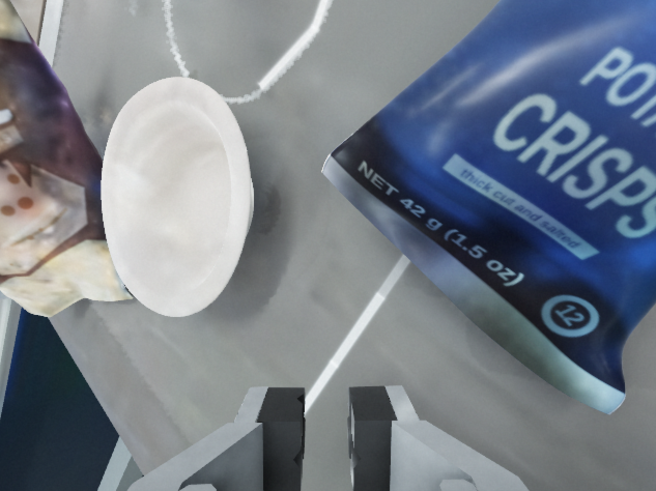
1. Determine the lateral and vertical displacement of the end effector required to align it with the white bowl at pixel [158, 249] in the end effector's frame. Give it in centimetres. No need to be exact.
left: 13 centimetres / up: 3 centimetres
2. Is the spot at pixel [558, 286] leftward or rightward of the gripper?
right
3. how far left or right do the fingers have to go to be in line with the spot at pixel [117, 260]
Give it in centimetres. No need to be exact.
left: 15 centimetres
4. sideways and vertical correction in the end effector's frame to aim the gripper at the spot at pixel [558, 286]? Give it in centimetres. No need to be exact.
right: 7 centimetres / up: 3 centimetres
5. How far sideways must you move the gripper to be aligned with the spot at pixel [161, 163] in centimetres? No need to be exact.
left: 13 centimetres
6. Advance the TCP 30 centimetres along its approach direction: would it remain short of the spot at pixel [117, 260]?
nope
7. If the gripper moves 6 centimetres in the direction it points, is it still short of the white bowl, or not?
yep
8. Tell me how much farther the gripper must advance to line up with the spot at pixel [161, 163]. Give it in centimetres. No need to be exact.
roughly 16 centimetres
